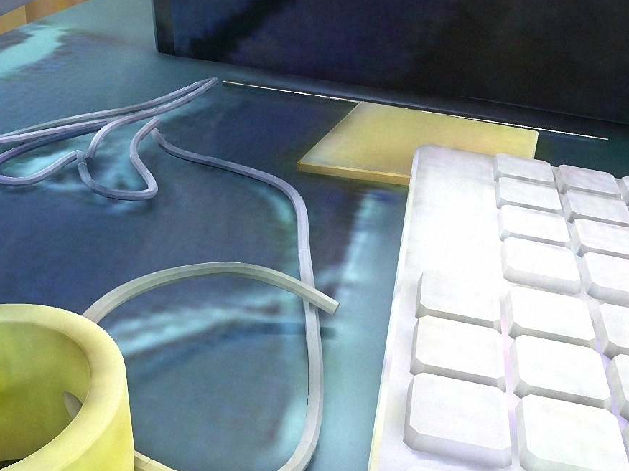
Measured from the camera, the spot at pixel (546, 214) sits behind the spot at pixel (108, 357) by 80 millimeters.
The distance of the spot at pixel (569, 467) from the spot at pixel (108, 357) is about 73 millimeters.
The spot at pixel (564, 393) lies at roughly 139 millimeters from the camera.
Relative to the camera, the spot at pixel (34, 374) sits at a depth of 136 millimeters.
